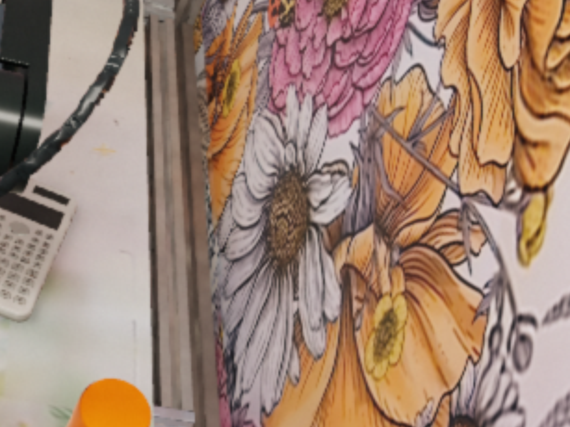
- the point at column 264, row 77 or the point at column 325, row 231 in front: The point at column 325, row 231
- nearest to cam (the point at column 468, row 245|the point at column 78, row 318): The point at column 468, row 245
- measured distance the point at column 309, row 199 to the point at column 264, row 77: 226 mm
- the point at column 496, row 175 distance from lens: 761 mm
- the point at column 309, row 199 depth: 1054 mm
